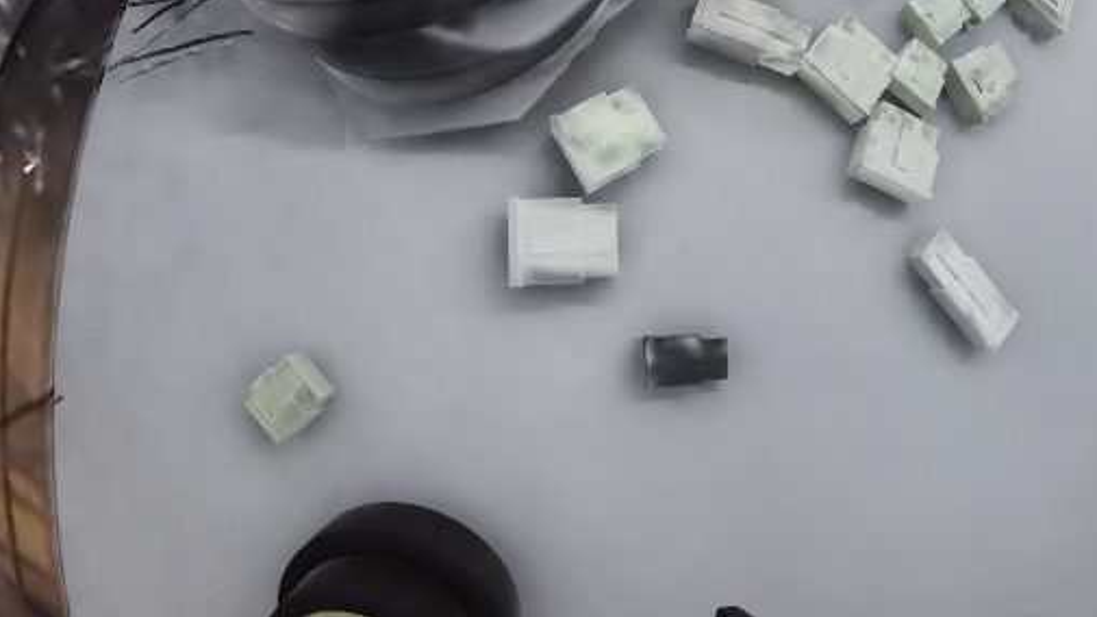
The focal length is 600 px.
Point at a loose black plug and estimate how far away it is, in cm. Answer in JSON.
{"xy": [709, 353], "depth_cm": 13.6}
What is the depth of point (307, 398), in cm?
13.0
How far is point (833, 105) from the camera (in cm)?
14.2
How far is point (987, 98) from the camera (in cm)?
13.6
